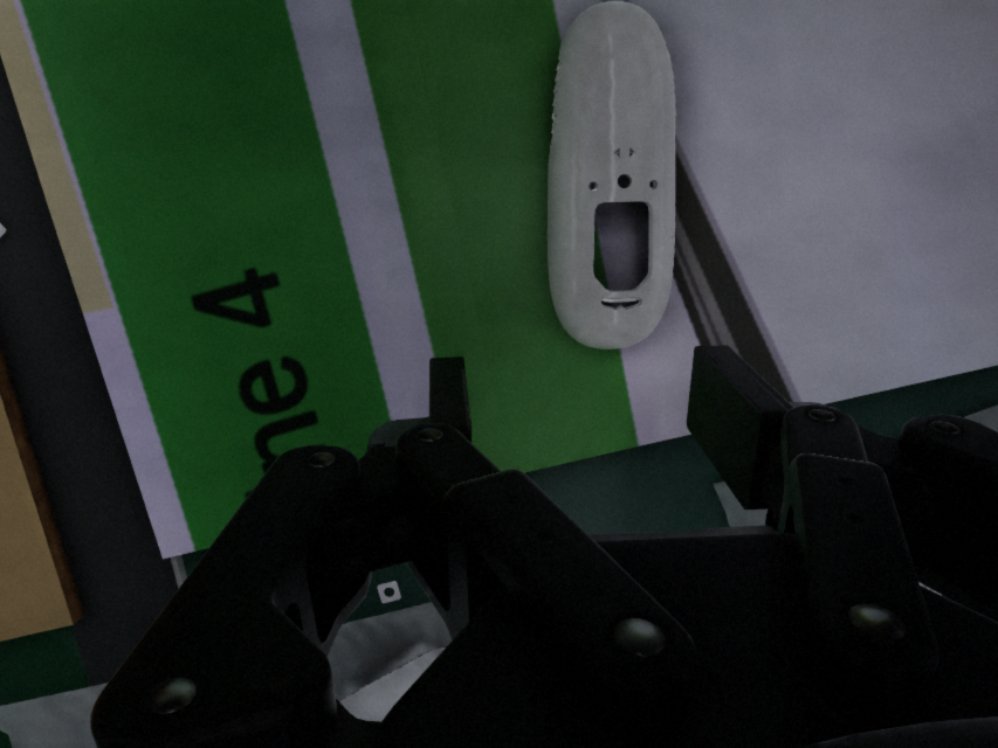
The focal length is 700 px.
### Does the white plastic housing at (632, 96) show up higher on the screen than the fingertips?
Yes.

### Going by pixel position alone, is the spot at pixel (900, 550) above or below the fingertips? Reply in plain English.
The spot at pixel (900, 550) appears below the fingertips in the photo.

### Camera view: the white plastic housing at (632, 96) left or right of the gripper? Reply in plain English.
The white plastic housing at (632, 96) is positioned to the gripper's right.

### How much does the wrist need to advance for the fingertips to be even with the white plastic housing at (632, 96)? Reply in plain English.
In the pointing direction, the distance still to close between the jaws and the white plastic housing at (632, 96) is 4.5 centimeters.

